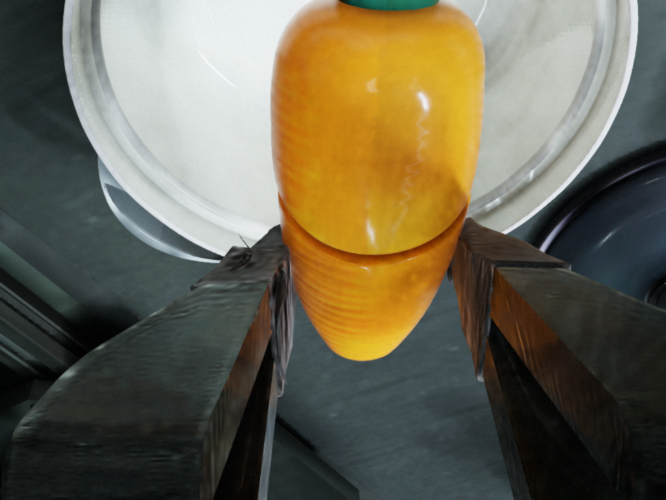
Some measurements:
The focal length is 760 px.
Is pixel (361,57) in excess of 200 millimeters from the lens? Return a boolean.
False
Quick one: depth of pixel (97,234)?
271 millimeters
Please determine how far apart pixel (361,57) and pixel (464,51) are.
16 millimeters
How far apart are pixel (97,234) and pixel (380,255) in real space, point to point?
172 millimeters
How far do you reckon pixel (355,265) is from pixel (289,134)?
24 millimeters
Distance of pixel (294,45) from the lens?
115 millimeters
